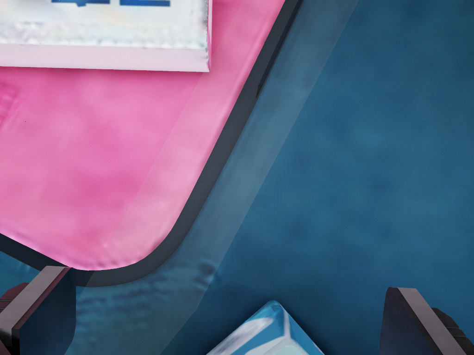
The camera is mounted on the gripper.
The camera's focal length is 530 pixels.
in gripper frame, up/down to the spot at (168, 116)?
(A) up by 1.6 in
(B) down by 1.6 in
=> (A)
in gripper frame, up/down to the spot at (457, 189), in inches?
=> up by 0.2 in
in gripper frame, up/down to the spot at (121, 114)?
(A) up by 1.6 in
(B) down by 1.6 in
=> (A)
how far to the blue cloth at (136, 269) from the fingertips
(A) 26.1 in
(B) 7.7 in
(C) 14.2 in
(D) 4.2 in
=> (D)
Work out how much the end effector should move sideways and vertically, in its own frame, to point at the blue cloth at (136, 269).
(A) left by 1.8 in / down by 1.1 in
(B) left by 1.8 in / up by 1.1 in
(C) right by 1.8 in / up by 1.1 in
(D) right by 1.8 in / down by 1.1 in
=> (A)
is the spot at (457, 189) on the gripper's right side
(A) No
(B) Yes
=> (B)
